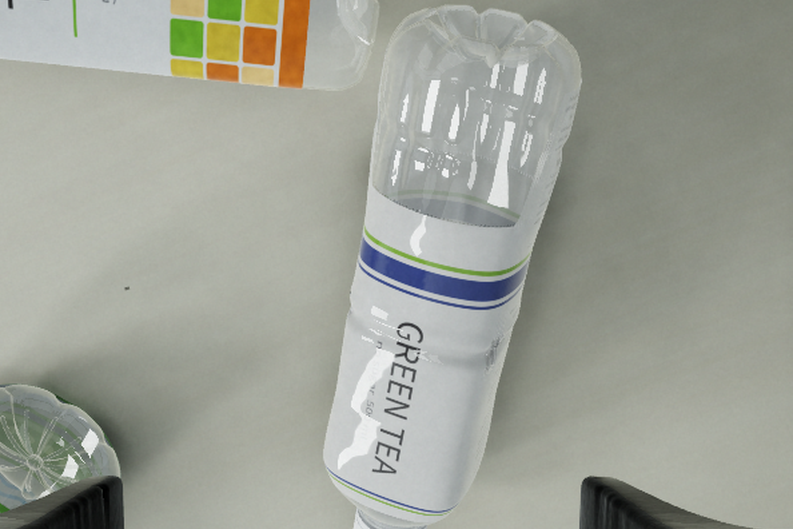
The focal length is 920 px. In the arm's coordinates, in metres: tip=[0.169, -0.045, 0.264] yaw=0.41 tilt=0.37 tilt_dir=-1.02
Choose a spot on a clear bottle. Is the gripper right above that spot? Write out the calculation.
Clear bottle: at (478, 82)
Where the gripper would land: (332, 203)
Gap right in the picture ≈ 0.042 m
Gap up in the picture ≈ 0.066 m
Picture right, in the arm's axes = (cos(yaw), sin(yaw)) = (cos(0.41), sin(0.41)) = (0.917, 0.399)
Picture up, in the arm's axes = (-sin(yaw), cos(yaw)) = (-0.399, 0.917)
Move = gap right × picture right + gap up × picture up = 0.042 × (0.917, 0.399) + 0.066 × (-0.399, 0.917) = (0.012, 0.077) m
New position = tip + move = (0.169, -0.045) + (0.012, 0.077) = (0.181, 0.032) m
Length of the move = √(0.012² + 0.077²) = 0.078 m
Lined up (within 0.02 m)? 0.078 ≥ 0.02, so no
